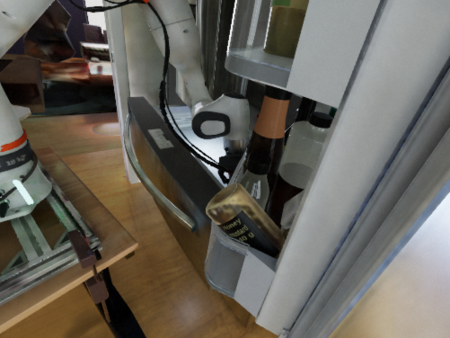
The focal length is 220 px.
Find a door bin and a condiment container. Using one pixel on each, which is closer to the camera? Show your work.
Door bin: at (229, 267), depth ≈ 26.5 cm
Condiment container: at (227, 209), depth ≈ 23.6 cm
Compare the depths: 23.6 < 26.5
Closer: condiment container
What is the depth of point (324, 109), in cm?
47.0
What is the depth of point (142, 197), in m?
1.66
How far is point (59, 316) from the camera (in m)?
0.97
